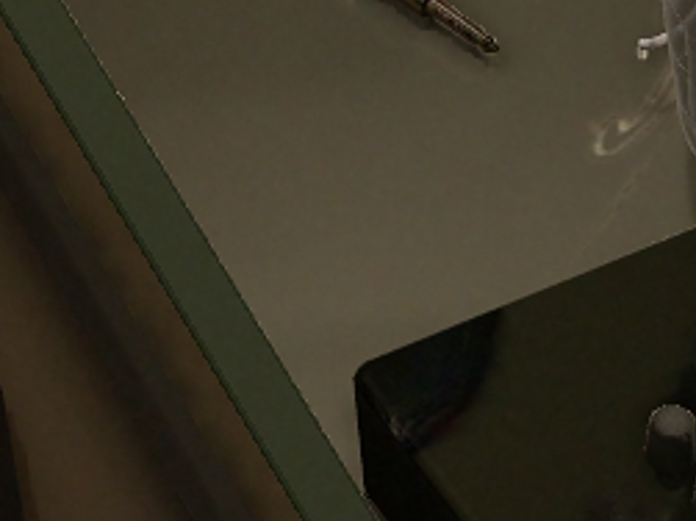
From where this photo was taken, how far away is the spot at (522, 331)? 2.09 m
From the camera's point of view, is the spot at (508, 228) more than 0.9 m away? Yes
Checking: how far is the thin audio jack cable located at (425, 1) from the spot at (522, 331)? 0.18 m
